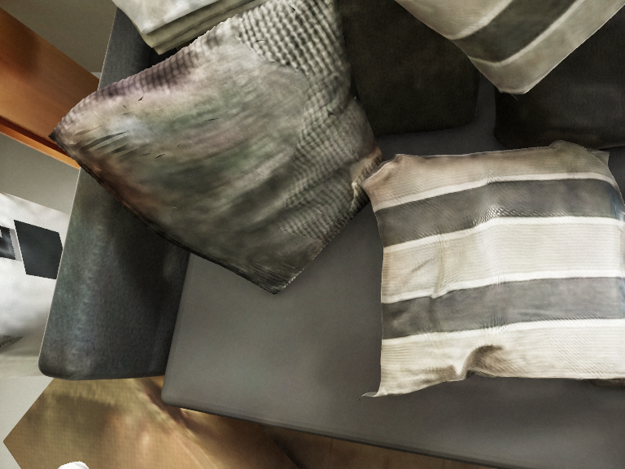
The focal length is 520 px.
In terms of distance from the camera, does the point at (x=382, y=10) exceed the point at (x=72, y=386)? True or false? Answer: false
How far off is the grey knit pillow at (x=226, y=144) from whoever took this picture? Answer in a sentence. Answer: In this image, the depth of the grey knit pillow at (x=226, y=144) is roughly 32.5 inches.
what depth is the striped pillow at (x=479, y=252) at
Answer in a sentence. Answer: The striped pillow at (x=479, y=252) has a depth from the camera of 33.0 inches.
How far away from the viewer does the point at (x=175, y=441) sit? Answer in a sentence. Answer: The point at (x=175, y=441) lies at roughly 45.1 inches from the camera.
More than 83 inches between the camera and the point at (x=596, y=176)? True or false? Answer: false
